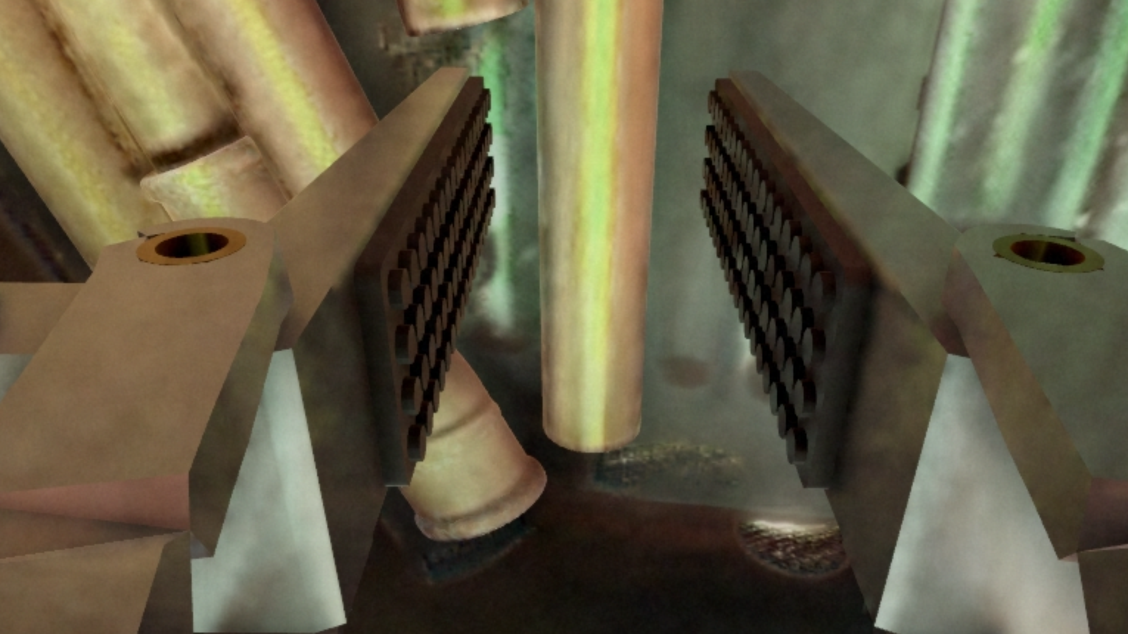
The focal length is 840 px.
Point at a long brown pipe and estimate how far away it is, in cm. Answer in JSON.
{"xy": [590, 111], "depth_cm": 12.8}
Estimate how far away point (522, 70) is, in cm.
14.3
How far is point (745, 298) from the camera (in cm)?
9.5
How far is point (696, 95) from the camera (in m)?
0.145
